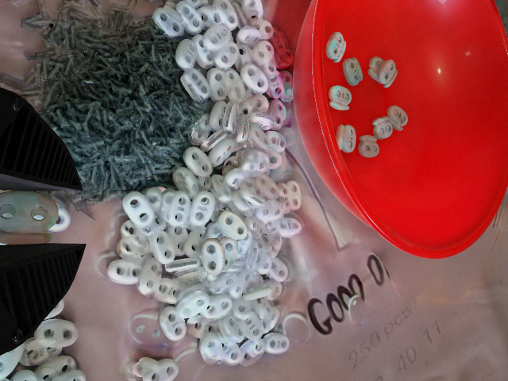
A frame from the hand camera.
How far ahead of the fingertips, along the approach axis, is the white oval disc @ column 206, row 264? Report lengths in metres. 0.144 m
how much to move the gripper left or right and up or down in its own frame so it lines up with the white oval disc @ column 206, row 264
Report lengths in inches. right: 1.0 in and down: 1.3 in
